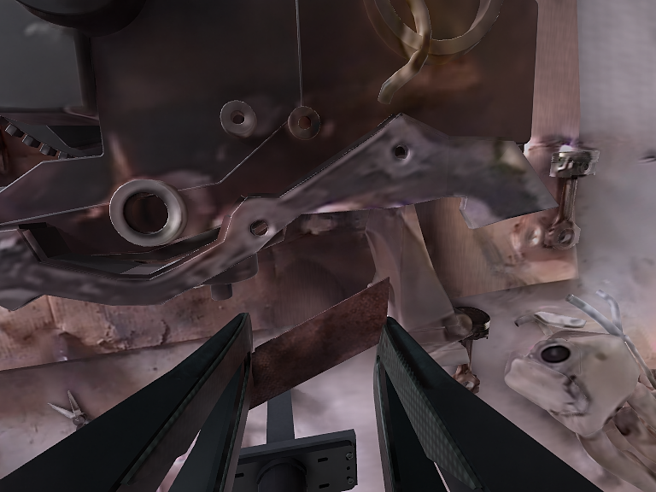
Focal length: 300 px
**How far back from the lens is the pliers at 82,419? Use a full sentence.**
The pliers at 82,419 sit 20 inches from the camera.

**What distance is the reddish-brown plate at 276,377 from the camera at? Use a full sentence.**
The camera depth at the reddish-brown plate at 276,377 is 4 inches.

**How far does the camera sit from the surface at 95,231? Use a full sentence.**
The surface at 95,231 has a depth from the camera of 5 inches.

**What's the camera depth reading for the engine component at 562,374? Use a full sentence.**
The camera is separated from the engine component at 562,374 by 20 inches.

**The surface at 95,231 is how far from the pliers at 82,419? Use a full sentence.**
Measured point to point, the pliers at 82,419 and the surface at 95,231 are 24 inches apart.

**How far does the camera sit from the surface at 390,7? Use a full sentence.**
The estimated depth of the surface at 390,7 from the camera is 5 inches.

